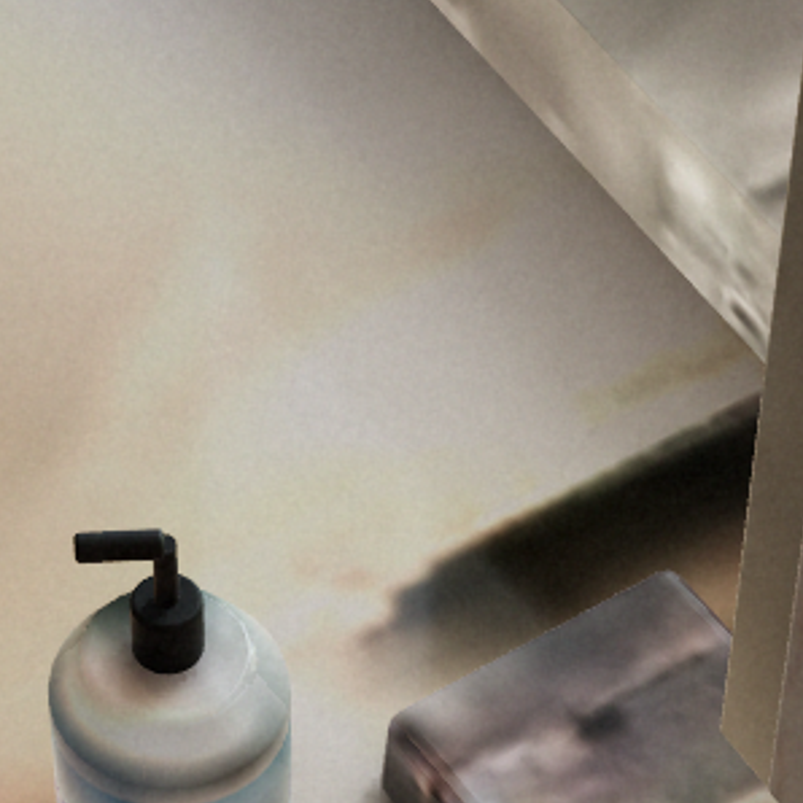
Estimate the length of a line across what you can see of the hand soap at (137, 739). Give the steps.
Real size ≈ 7.9 cm
Edge pixels: (51, 741), (290, 737)
Size in pixels = sqrt((290 - 51)^2 + (741 - 737)^2) = 239 px
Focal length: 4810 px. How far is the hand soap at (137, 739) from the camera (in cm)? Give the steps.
Depth = focal length * real size / size in pixels = 4810 * 7.9 / 239 = 159.0 cm
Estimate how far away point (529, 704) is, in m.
1.65
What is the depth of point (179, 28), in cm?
190.8
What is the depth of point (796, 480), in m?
1.15
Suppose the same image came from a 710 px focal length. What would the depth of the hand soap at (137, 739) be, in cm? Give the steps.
Depth = focal length * real size / size in pixels = 710 * 7.9 / 239 = 23.5 cm
